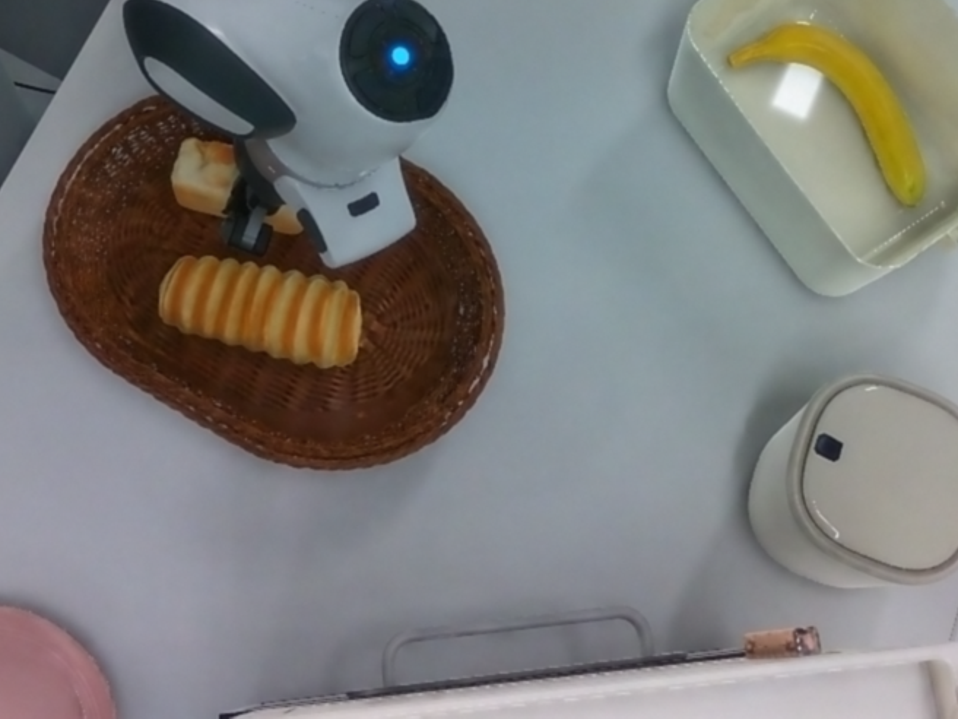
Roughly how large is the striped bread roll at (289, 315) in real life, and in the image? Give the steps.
Real span ≈ 15.1 cm
Edge pixels: (159, 290), (360, 329)
Apparent span = √((360 − 159)² + (329 − 290)²) = 205 px
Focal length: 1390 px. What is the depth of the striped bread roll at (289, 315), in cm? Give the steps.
Distance = focal length × real span / apparent span = 1390 × 15.1 / 205 = 102.4 cm
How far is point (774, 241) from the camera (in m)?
1.102
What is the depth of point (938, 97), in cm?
111.9
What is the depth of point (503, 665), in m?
1.003
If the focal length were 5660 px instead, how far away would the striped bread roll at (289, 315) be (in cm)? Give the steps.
Distance = focal length × real span / apparent span = 5660 × 15.1 / 205 = 416.9 cm
